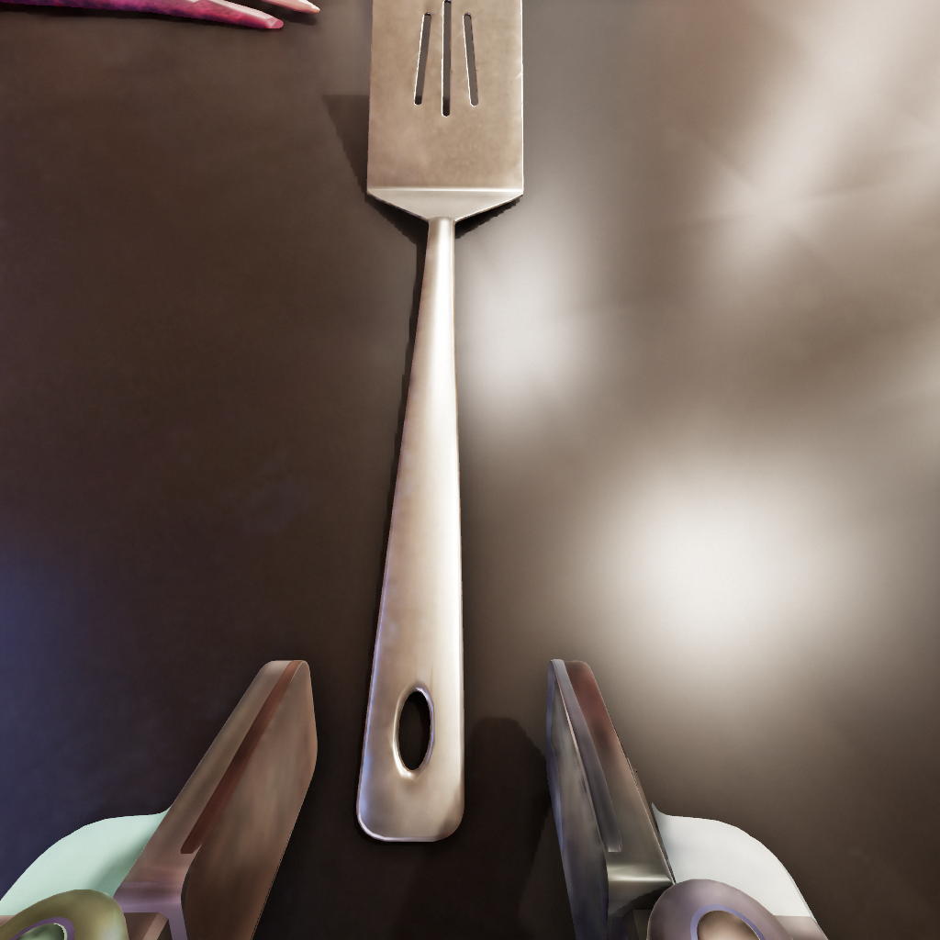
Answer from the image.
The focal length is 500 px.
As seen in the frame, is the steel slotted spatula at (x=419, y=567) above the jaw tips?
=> Yes.
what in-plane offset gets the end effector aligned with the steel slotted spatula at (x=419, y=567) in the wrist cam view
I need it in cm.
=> Left by 0.4 cm, then up by 1.4 cm.
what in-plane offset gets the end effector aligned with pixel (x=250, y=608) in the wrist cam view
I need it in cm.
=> Left by 4.0 cm, then up by 0.5 cm.
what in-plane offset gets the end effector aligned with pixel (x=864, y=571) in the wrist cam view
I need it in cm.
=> Right by 9.4 cm, then up by 1.0 cm.
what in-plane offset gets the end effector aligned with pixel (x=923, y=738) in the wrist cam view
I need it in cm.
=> Right by 9.2 cm, then down by 1.3 cm.
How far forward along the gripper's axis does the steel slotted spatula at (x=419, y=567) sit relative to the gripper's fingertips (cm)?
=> 2.3 cm.
